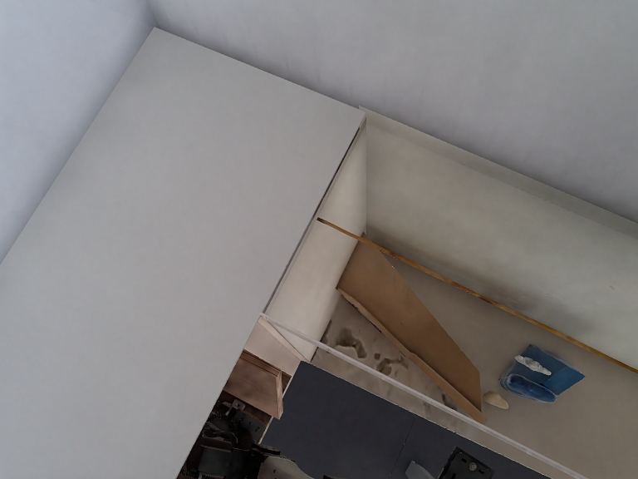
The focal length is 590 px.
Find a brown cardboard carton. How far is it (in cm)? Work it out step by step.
Pixel: (449, 365)
Opposite edges: (401, 352), (435, 318)
Size in pixels = √((435 - 401)² + (352 - 318)²) = 48 px
Real size ≈ 8.8 cm
Distance = focal length × real size / size in pixels = 590 × 8.8 / 48 = 108.2 cm
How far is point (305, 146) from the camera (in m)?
0.72
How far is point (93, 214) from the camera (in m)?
0.72
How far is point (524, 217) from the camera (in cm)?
78.1
